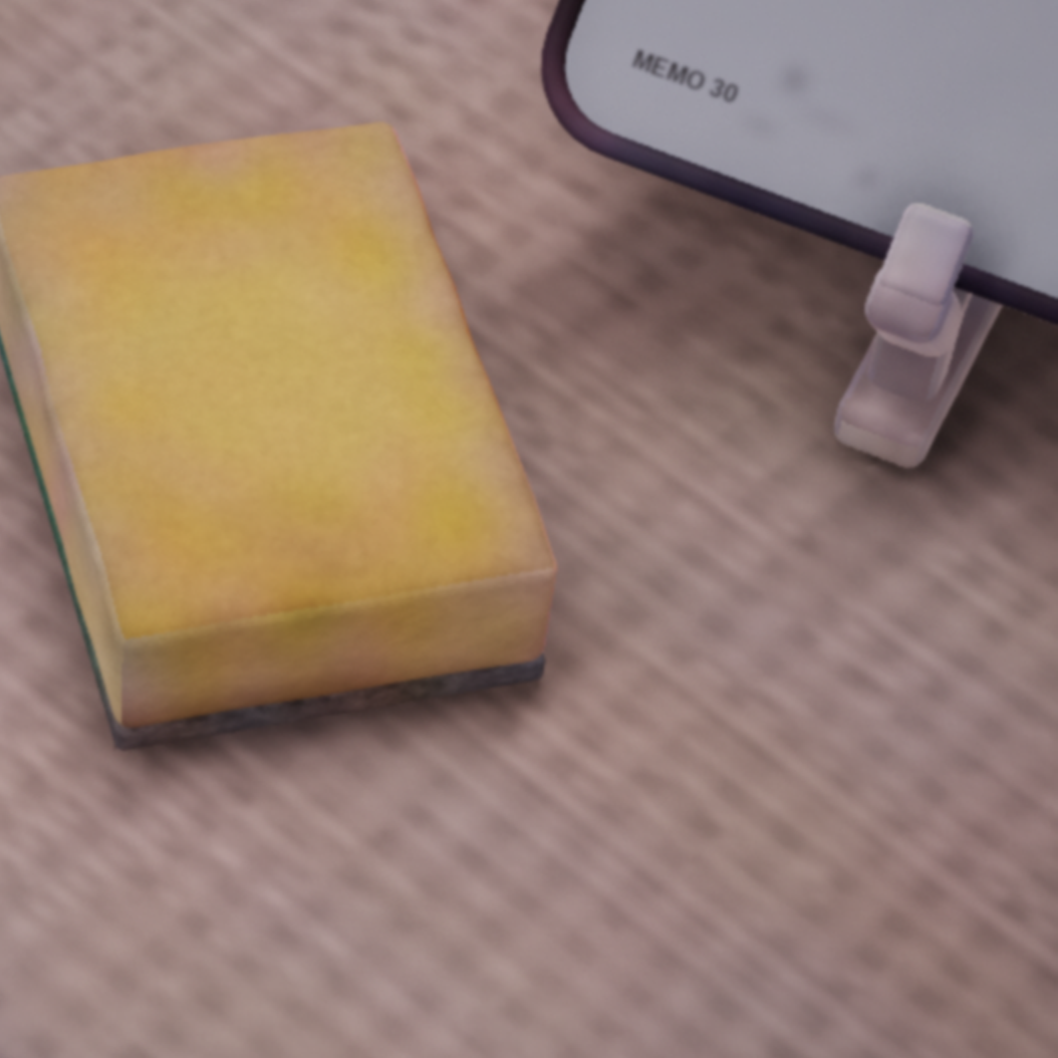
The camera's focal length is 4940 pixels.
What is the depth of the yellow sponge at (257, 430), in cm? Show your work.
Actual size ~ 7.3 cm
Endpoints: (42, 494), (481, 365)
Size in pixels = sqrt((481 - 42)**2 + (494 - 365)**2) = 458 px
Depth = focal length * actual size / size in pixels = 4940 * 7.3 / 458 = 78.7 cm
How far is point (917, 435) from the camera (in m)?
0.809
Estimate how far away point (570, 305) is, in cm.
83.6
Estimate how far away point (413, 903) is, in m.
0.755
